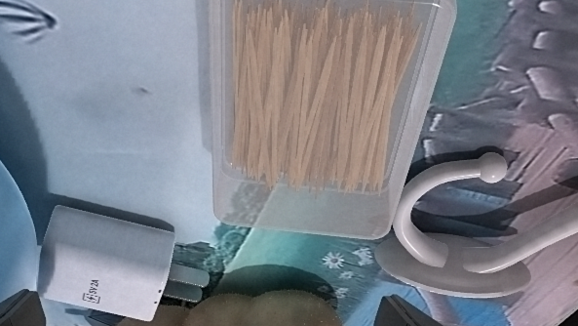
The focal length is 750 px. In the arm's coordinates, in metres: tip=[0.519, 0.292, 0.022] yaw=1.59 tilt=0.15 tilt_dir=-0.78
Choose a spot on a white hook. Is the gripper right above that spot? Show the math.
White hook: at (488, 265)
Where the gripper would land: (243, 65)
Offset right in the picture ≈ 0.083 m
Offset up in the picture ≈ -0.086 m
Picture right, in the arm's axes = (cos(yaw), sin(yaw)) = (cos(1.59), sin(1.59)) = (-0.019, 1.000)
Picture up, in the arm's axes = (-sin(yaw), cos(yaw)) = (-1.000, -0.019)
Move = offset right × picture right + offset up × picture up = 0.083 × (-0.019, 1.000) + (-0.086) × (-1.000, -0.019) = (0.084, 0.085) m
Goal = tip + move = (0.519, 0.292) + (0.084, 0.085) = (0.603, 0.377) m
Distance to move = √(0.084² + 0.085²) = 0.120 m
Lined up (within 0.02 m)? 0.120 ≥ 0.02, so no
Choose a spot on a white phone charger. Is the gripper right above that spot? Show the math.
White phone charger: at (133, 274)
Where the gripper would land: (243, 65)
Offset right in the picture ≈ -0.036 m
Offset up in the picture ≈ -0.109 m
Picture right, in the arm's axes = (cos(yaw), sin(yaw)) = (cos(1.59), sin(1.59)) = (-0.019, 1.000)
Picture up, in the arm's axes = (-sin(yaw), cos(yaw)) = (-1.000, -0.019)
Move = offset right × picture right + offset up × picture up = -0.036 × (-0.019, 1.000) + (-0.109) × (-1.000, -0.019) = (0.110, -0.034) m
Goal = tip + move = (0.519, 0.292) + (0.110, -0.034) = (0.629, 0.258) m
Distance to move = √(0.110² + (-0.034)²) = 0.115 m
Lined up (within 0.02 m)? 0.115 ≥ 0.02, so no
